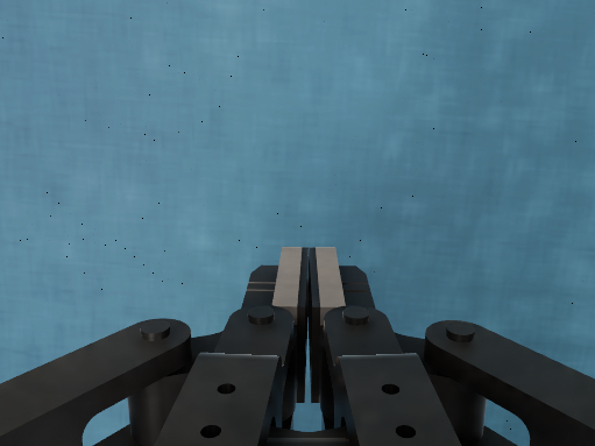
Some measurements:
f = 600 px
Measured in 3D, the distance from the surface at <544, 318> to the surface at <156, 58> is 18.4 centimeters.
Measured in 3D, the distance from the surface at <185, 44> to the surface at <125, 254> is 8.6 centimeters.
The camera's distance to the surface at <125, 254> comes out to 24.7 centimeters.
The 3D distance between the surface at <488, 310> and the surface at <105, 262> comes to 15.7 centimeters.
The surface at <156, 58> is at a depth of 22.7 centimeters.
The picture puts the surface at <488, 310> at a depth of 24.4 centimeters.
